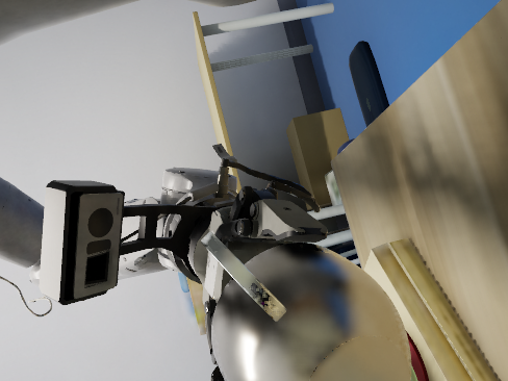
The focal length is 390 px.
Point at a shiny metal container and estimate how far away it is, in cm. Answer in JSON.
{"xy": [280, 357], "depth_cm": 13.6}
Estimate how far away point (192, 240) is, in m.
0.292
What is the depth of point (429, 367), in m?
0.335
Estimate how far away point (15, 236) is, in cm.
51.5
